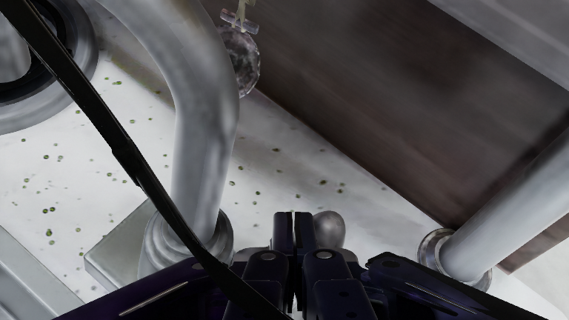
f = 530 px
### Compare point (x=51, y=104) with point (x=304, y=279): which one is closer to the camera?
The nearer one is point (x=304, y=279).

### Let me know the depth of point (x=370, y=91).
Looks like 0.299 meters.

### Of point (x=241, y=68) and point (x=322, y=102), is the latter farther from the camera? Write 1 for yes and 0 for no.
1

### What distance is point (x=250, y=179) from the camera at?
0.325 meters, roughly.

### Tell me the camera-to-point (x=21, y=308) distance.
0.295 meters from the camera.

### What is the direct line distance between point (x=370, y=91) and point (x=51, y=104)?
It comes to 0.187 meters.

